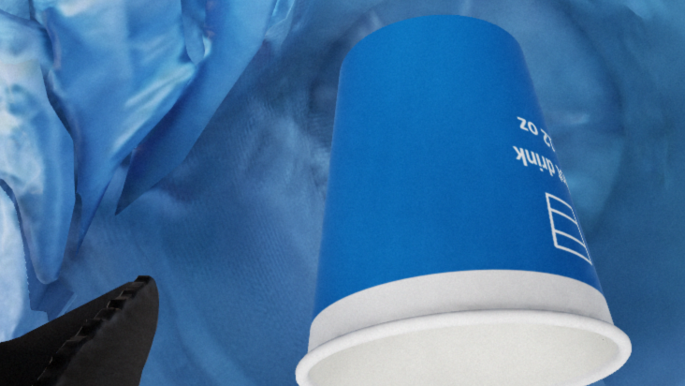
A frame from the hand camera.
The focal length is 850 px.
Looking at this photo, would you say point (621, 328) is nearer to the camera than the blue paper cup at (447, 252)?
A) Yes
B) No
B
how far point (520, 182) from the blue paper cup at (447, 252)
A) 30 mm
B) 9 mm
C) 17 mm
A
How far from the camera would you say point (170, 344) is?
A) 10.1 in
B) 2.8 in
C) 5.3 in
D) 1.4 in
A
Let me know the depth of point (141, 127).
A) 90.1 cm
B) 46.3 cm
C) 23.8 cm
C
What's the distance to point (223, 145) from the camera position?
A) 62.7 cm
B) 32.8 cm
B
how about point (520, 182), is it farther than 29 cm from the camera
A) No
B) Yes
A
